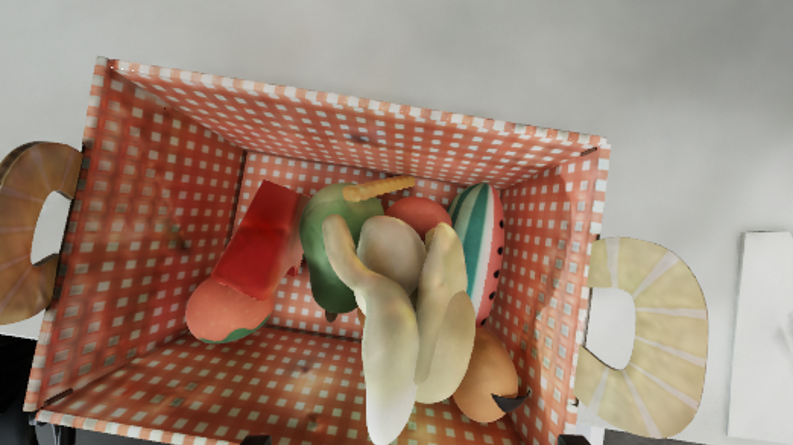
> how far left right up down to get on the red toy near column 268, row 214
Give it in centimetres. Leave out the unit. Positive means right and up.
[-8.8, 6.9]
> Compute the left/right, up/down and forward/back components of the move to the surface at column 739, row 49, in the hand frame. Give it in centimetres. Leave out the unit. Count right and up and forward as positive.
[28.0, 21.1, 15.1]
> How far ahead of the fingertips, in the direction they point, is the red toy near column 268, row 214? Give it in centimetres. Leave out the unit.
8.5
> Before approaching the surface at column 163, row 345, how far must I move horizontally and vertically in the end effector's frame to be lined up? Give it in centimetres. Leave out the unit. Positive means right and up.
[-16.4, -1.6]
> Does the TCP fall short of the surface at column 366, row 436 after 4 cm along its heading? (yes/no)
yes
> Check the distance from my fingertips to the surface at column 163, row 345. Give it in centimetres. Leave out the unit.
19.6
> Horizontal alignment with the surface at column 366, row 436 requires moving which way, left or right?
left
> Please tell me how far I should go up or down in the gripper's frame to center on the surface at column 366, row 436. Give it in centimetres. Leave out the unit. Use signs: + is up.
-4.6
